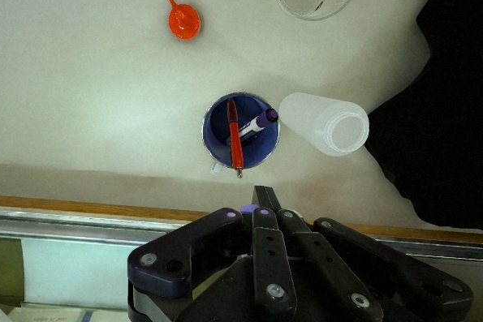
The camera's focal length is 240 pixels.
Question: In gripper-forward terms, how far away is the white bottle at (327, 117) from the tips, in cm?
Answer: 6.3 cm

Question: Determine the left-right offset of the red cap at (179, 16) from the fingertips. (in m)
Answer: 0.080 m left

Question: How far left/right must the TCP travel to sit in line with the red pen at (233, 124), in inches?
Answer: 0.6 in left

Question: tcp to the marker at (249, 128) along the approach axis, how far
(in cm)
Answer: 14.5 cm

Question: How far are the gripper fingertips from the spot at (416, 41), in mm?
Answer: 357 mm

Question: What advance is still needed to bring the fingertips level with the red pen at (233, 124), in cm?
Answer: 16.6 cm

